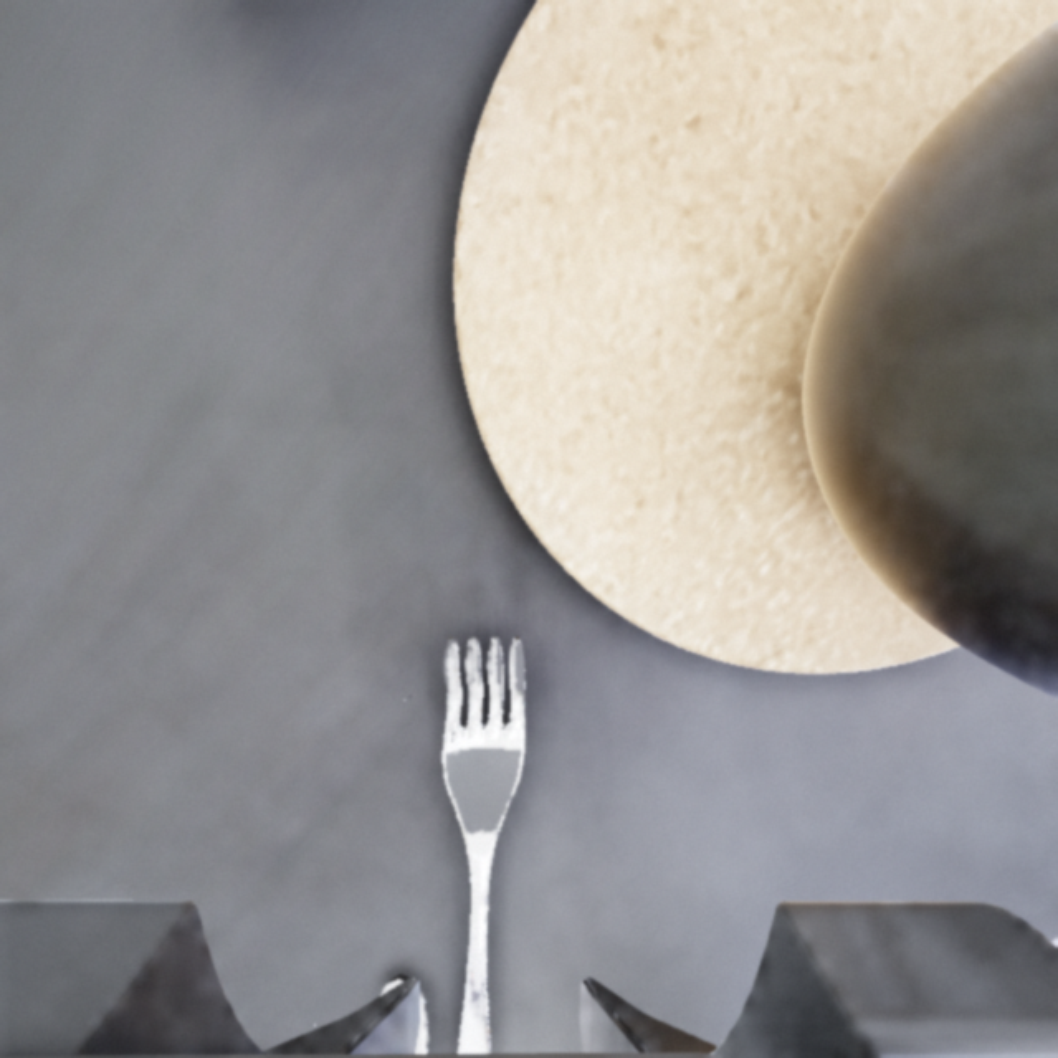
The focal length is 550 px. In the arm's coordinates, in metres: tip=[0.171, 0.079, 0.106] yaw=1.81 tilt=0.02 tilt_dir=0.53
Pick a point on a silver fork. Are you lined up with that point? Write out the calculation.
Silver fork: at (493, 756)
Spot straight below the gripper: (503, 870)
Error right in the picture ≈ -0.003 m
Error up in the picture ≈ 0.039 m
Picture right, in the arm's axes = (cos(yaw), sin(yaw)) = (cos(1.81), sin(1.81)) = (-0.237, 0.972)
Picture up, in the arm's axes = (-sin(yaw), cos(yaw)) = (-0.972, -0.237)
Move = error right × picture right + error up × picture up = -0.003 × (-0.237, 0.972) + 0.039 × (-0.972, -0.237) = (-0.037, -0.012) m
New position = tip + move = (0.171, 0.079) + (-0.037, -0.012) = (0.134, 0.067) m
Length of the move = √((-0.037)² + (-0.012)²) = 0.039 m
Lined up (within 0.02 m)? 0.039 ≥ 0.02, so no
